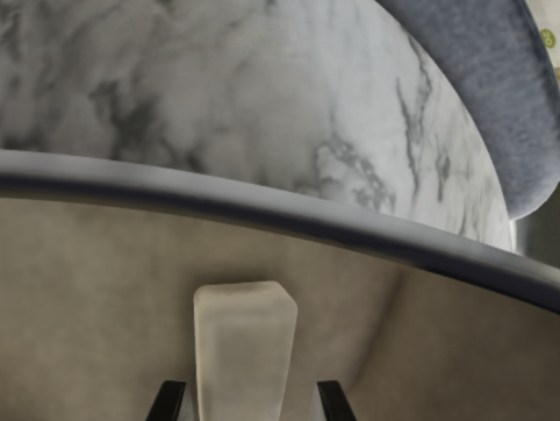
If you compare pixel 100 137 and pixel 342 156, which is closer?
pixel 100 137

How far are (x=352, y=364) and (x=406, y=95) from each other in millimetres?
131

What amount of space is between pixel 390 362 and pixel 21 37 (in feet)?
0.605

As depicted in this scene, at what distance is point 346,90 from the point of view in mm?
119

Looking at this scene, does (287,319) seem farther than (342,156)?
No

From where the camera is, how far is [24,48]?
0.062 m

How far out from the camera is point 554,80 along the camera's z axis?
136 mm

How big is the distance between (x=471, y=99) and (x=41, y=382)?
0.992 feet

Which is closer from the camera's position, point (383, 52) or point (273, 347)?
point (273, 347)

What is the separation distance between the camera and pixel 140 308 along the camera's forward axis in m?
0.079

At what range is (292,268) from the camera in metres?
0.094

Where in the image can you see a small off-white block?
(263, 320)

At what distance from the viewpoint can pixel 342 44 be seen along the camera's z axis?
0.116 meters

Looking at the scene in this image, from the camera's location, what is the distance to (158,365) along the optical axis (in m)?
0.085

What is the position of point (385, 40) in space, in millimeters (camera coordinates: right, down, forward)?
(54, -84, 127)

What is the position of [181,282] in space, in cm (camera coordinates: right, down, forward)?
(-2.8, 2.1, 8.2)

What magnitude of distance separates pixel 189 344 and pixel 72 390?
0.162ft

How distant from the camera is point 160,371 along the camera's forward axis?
0.086 meters
